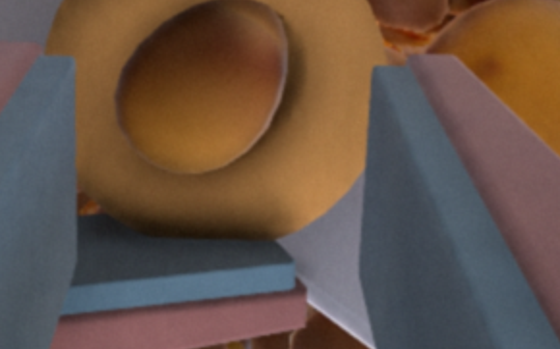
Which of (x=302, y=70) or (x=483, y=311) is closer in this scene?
(x=483, y=311)

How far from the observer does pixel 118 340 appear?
12.5cm

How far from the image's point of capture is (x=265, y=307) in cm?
13.0

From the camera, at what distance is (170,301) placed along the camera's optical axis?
127 mm

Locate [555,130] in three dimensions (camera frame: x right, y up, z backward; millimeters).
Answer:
(41, 7, -193)

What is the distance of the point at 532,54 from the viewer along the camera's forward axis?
0.638 ft

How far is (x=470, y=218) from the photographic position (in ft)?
0.236

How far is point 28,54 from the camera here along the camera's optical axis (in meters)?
0.102

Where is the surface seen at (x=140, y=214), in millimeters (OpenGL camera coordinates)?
(-15, -4, -135)

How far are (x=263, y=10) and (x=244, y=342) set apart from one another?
400 millimetres

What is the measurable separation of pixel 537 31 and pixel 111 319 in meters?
0.098

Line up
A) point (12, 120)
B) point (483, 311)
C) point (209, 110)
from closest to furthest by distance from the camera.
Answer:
1. point (483, 311)
2. point (12, 120)
3. point (209, 110)

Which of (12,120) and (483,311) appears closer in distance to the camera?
(483,311)

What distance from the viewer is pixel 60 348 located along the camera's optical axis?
0.123 metres

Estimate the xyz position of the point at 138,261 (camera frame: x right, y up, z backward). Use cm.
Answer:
(-1.5, -0.9, -12.9)

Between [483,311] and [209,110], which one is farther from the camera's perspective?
[209,110]

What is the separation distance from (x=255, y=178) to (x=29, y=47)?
0.119ft

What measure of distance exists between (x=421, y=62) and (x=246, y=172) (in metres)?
0.034

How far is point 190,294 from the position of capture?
0.127 metres

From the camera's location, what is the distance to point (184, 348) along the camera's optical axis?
128mm

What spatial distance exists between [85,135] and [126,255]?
13 mm

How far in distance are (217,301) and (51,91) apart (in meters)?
0.040

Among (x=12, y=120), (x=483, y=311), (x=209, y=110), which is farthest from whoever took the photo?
(x=209, y=110)
